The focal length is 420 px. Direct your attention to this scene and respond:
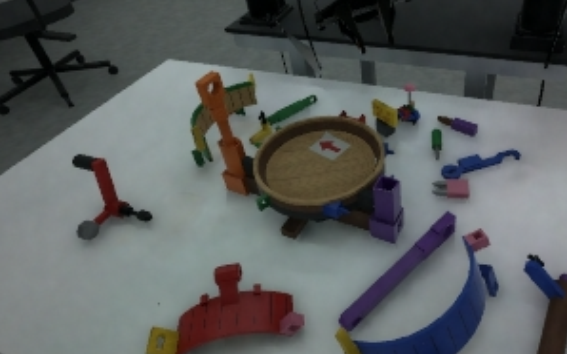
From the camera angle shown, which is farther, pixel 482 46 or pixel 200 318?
pixel 482 46

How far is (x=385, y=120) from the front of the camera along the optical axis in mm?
714

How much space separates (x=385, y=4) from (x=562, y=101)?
1754mm

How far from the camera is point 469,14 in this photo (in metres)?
0.844

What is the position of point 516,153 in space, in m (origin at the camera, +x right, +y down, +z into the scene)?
(0.373, -0.036, 0.628)

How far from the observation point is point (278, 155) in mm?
672

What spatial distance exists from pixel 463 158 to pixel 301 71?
1.541ft

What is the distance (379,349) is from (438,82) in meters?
1.980

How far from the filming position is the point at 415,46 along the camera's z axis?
77.8 cm

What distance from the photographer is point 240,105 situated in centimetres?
83.4

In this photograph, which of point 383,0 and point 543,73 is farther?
point 543,73

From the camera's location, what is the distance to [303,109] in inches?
33.00

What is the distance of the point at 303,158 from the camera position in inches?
25.93

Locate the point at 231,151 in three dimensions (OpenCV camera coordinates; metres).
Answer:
(-0.073, -0.039, 0.641)

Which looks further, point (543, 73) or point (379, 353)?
point (543, 73)

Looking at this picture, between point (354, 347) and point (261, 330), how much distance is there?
11.3 centimetres

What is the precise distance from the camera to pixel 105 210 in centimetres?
70.5
